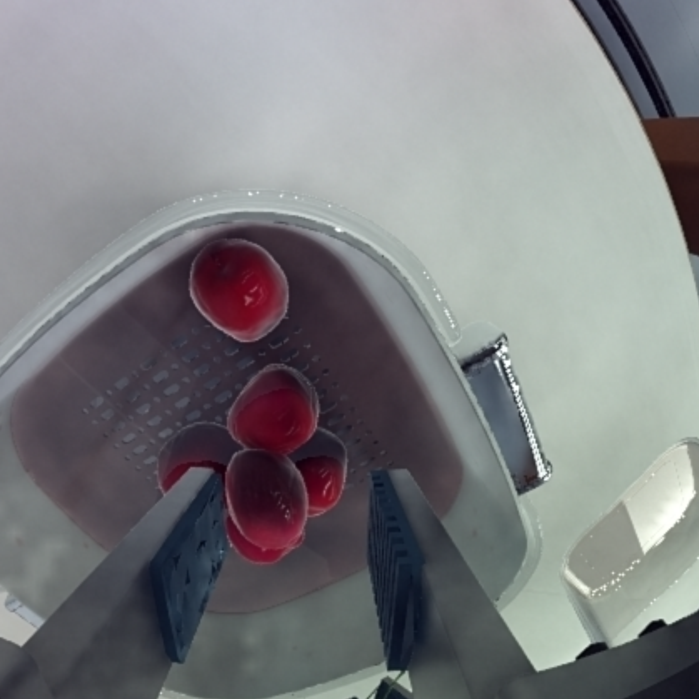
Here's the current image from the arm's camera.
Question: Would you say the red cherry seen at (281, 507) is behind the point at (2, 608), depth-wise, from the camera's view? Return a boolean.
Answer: false

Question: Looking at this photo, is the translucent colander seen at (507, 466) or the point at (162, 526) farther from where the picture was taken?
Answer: translucent colander seen at (507, 466)

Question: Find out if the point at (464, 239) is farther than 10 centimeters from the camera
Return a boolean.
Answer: true

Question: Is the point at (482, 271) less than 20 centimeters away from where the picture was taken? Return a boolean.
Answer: true

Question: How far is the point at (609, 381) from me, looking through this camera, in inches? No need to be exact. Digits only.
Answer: 7

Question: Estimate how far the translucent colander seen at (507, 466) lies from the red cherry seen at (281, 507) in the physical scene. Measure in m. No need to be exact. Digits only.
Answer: 0.06

